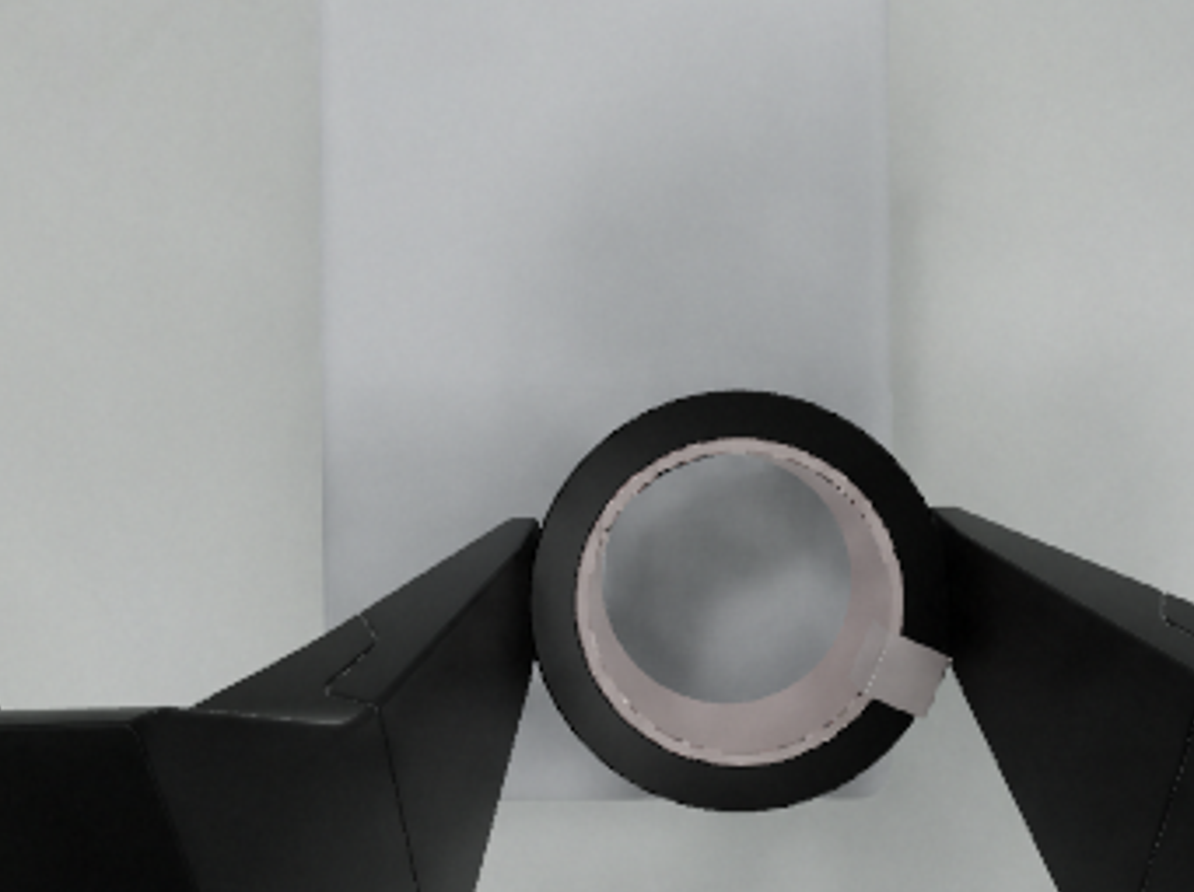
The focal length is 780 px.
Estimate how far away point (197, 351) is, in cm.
19.6
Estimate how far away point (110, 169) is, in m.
0.20
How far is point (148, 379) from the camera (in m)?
0.20
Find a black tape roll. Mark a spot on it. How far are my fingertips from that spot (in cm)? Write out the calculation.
Where the fingertips would meet: at (718, 549), depth ≈ 11.2 cm
Black tape roll: at (887, 687), depth ≈ 9.8 cm
Forward = object depth - fingertip depth = 9.8 - 11.2 = -1.4 cm
Right of the fingertips ≈ 2.0 cm
Down from the fingertips ≈ 1.6 cm
Distance = √(forward² + right² + down²) = √((-1.4)² + 2.0² + 1.6²) = 2.9 cm
